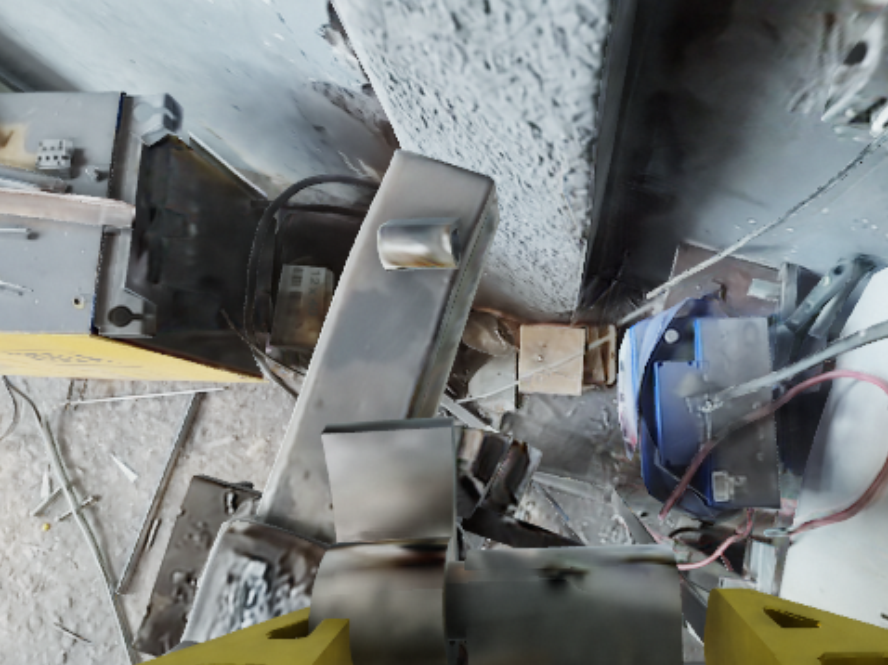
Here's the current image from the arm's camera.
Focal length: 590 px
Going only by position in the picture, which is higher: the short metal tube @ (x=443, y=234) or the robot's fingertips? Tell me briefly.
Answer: In the picture, the short metal tube @ (x=443, y=234) appears higher than the robot's fingertips.
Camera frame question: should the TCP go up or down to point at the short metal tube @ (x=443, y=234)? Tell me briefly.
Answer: The answer is up.
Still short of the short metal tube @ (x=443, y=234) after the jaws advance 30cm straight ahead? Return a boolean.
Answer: false
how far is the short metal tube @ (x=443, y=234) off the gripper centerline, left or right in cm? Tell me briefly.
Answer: 4.0cm to the left, approximately.
